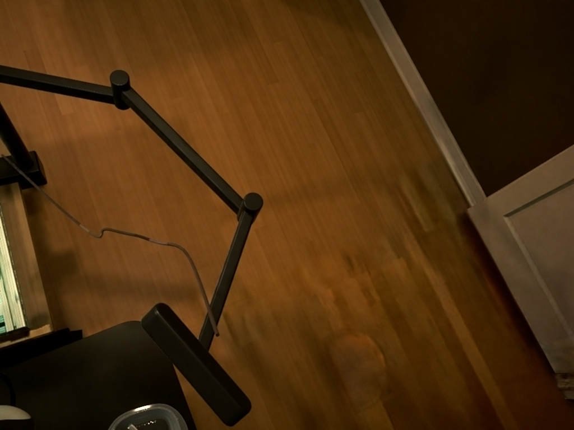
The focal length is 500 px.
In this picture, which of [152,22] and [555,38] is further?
[152,22]

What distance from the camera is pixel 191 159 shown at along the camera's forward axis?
0.828 m

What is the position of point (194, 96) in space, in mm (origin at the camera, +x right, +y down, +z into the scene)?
(-417, -538, 2246)

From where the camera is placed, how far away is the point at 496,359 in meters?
2.163

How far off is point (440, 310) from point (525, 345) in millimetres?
427

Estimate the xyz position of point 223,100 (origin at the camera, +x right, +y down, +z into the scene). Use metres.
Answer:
(-0.291, -0.524, 2.272)

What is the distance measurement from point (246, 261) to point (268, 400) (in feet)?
1.796

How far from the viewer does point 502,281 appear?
2.297 meters

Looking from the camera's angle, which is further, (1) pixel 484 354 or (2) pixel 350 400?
(1) pixel 484 354

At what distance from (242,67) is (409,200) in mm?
1006

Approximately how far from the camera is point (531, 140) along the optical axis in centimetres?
197.6

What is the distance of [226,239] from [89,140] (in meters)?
0.705

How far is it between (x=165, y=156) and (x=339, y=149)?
31.41 inches

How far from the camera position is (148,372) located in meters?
1.186

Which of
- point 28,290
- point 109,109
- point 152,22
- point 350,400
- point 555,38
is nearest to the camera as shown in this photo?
point 28,290

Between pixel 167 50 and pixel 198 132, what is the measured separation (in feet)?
1.450

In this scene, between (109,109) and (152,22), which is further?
(152,22)

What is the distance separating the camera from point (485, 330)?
219.7cm

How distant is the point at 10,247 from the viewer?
1152 mm

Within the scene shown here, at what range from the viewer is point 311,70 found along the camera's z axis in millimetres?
2438

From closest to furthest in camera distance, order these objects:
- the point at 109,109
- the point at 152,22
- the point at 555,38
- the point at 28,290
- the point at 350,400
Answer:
the point at 28,290
the point at 555,38
the point at 350,400
the point at 109,109
the point at 152,22

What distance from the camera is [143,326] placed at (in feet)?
2.006

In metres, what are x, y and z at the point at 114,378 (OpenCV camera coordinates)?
(-0.406, 0.383, 1.165)
